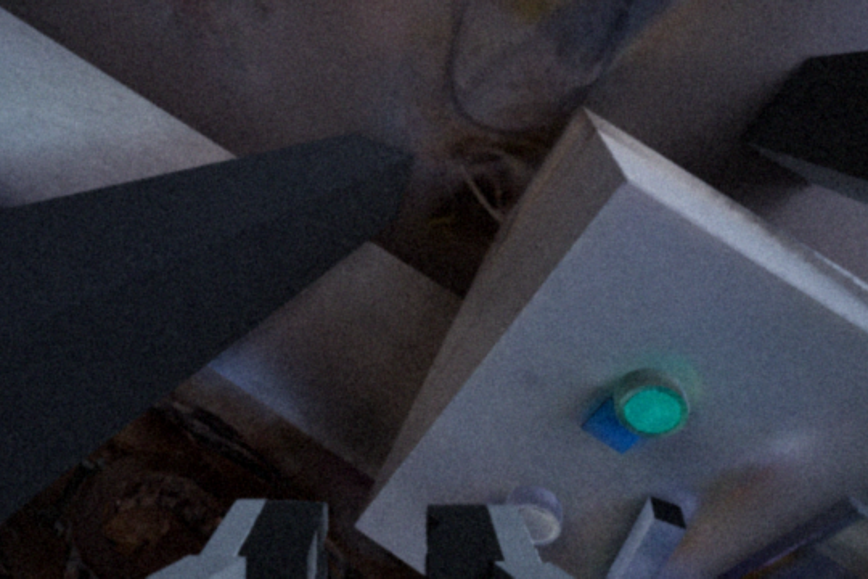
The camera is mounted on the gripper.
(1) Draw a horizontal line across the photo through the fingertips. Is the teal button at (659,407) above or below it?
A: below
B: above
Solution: B: above
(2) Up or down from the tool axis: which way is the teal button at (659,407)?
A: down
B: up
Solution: A: down
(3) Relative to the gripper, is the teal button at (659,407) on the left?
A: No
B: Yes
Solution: A: No
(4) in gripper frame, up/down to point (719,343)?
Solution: Up: 0.010 m.
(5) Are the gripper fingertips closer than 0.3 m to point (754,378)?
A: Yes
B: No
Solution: A: Yes
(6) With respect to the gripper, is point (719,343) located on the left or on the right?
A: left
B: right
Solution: B: right
